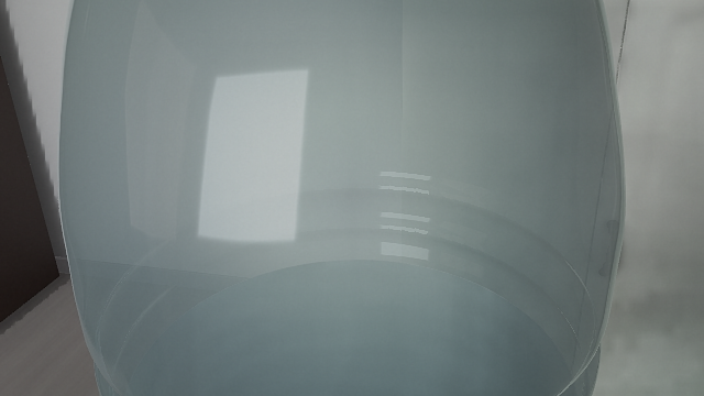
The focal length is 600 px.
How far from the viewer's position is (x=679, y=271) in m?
1.283

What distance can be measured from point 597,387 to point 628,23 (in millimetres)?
852

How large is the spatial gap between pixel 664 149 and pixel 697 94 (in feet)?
0.387

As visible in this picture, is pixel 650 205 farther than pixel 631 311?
No

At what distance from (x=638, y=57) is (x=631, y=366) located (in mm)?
720

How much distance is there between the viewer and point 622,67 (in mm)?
1145

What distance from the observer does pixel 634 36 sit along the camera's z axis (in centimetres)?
111.9

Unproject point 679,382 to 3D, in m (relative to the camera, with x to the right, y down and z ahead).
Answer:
(0.755, 0.425, 1.391)

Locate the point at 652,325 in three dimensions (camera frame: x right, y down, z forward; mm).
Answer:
(673, 284, 1348)

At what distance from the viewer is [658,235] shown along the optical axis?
1262 millimetres

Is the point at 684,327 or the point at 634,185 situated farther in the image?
the point at 684,327

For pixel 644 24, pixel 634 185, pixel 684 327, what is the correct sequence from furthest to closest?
pixel 684 327
pixel 634 185
pixel 644 24

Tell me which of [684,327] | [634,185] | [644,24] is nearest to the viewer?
[644,24]

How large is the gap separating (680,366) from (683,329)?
0.103 m

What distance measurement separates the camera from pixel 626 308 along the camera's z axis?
53.05 inches

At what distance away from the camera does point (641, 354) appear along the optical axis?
1386 mm

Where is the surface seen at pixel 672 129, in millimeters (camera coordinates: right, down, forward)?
(621, -133, 1169)

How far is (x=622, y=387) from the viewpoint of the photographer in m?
1.434

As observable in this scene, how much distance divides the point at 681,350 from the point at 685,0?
76.4 centimetres

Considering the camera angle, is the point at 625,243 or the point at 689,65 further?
the point at 625,243

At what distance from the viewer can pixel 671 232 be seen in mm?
1253

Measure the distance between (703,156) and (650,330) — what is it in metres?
0.419

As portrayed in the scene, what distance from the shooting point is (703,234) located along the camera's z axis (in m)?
1.238
